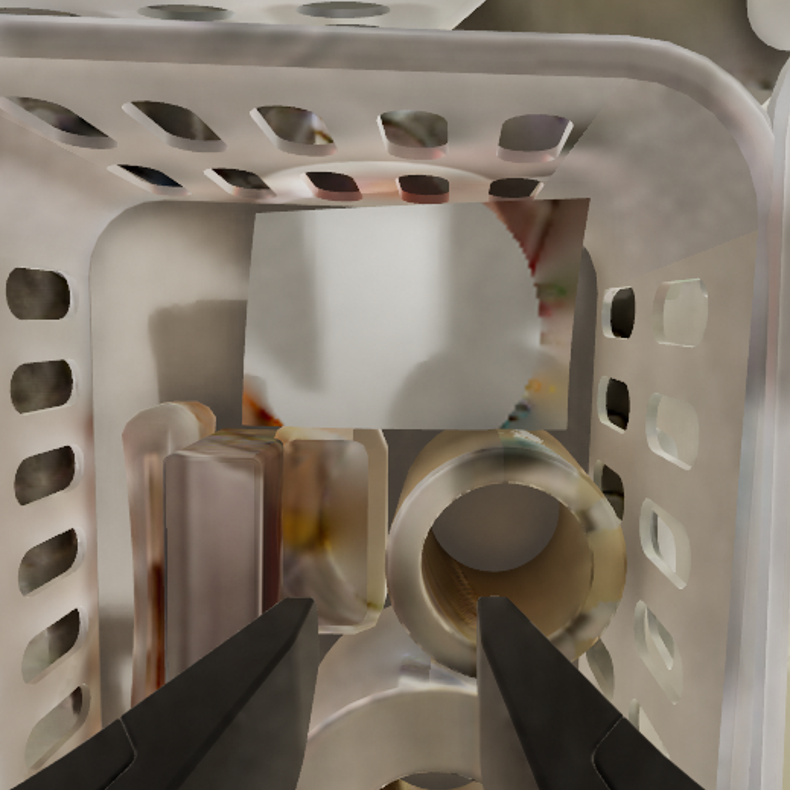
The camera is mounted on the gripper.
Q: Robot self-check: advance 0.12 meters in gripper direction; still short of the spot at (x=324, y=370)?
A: no
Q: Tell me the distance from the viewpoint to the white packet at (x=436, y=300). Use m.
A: ~0.144 meters
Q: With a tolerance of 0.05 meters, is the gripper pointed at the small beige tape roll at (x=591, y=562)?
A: yes
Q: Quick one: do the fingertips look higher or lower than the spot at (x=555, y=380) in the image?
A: lower
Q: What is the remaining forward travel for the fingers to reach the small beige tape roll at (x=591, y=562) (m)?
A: ~0.020 meters
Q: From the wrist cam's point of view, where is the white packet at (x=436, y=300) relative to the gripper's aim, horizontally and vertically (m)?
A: right 0.005 meters; up 0.038 meters
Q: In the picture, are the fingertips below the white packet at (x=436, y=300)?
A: yes
